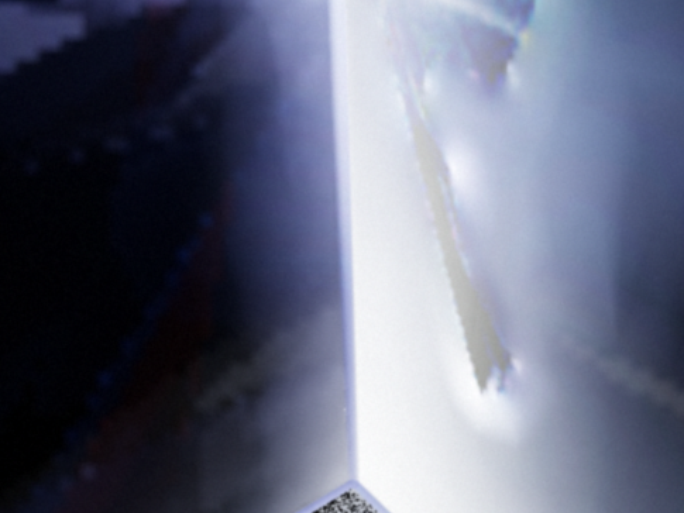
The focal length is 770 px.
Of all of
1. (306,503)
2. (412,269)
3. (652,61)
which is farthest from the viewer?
(306,503)

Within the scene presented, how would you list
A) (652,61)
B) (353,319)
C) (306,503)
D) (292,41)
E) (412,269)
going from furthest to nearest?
(306,503) → (353,319) → (412,269) → (292,41) → (652,61)

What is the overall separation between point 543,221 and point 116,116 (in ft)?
0.562

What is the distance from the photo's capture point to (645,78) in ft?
0.784

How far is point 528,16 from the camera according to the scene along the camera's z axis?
0.871 feet

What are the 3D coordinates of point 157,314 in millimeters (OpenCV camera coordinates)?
(-86, 27, 354)

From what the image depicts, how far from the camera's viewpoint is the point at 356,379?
0.456m

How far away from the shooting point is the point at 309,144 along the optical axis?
0.369 m

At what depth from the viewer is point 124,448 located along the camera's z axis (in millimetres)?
375

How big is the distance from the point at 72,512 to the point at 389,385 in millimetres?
175

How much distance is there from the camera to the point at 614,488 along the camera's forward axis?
31.3cm

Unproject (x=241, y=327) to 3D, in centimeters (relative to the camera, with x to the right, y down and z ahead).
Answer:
(-5.1, 3.6, 39.0)

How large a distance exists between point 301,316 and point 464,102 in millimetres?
159

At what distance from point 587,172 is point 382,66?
10.9 centimetres

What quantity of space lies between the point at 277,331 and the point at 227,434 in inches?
2.48

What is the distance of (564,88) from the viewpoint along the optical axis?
26.4 cm

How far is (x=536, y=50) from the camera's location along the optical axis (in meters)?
0.268

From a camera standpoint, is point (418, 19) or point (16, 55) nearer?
point (16, 55)

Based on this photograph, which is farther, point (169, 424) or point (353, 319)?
point (353, 319)

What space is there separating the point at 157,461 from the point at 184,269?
10.7 centimetres

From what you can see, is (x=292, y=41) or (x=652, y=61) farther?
(x=292, y=41)

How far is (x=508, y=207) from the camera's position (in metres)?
0.306

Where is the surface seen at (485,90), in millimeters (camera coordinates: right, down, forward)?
(54, -63, 293)
